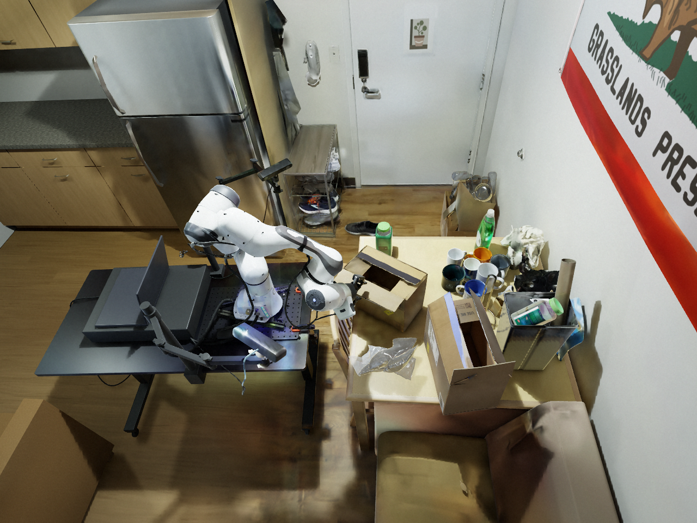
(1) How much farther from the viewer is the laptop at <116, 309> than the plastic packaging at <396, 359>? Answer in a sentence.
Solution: Along the optical axis, the laptop at <116, 309> lies beyond the plastic packaging at <396, 359> by 0.29 m.
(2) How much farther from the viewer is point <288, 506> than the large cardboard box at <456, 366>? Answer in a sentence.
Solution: Along the optical axis, point <288, 506> lies beyond the large cardboard box at <456, 366> by 0.72 m.
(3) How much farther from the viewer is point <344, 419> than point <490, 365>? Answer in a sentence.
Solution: Along the optical axis, point <344, 419> lies beyond point <490, 365> by 1.07 m.
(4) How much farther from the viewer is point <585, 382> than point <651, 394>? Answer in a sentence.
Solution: Along the optical axis, point <585, 382> lies beyond point <651, 394> by 0.40 m.
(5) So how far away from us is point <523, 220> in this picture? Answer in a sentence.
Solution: The scene depth at point <523, 220> is 2.38 m.
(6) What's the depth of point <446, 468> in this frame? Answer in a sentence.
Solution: Point <446, 468> lies at roughly 1.74 m from the camera.
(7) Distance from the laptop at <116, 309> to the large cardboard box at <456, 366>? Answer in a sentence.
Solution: The actual distance between the large cardboard box at <456, 366> and the laptop at <116, 309> is close to 1.51 m.
